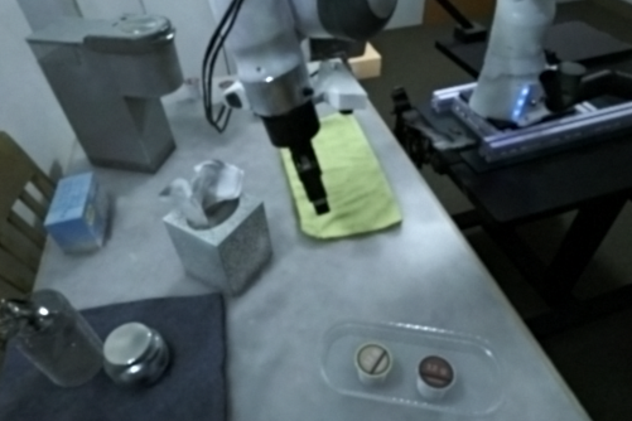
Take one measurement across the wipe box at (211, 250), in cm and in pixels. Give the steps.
Physical size ≈ 15.4 cm
Opposite edges: (179, 258), (269, 236)
Size in the image = √((269 − 179)² + (258 − 236)²) = 93 px
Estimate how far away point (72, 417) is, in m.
0.57
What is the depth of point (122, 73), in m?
0.78
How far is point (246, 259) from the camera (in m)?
0.69
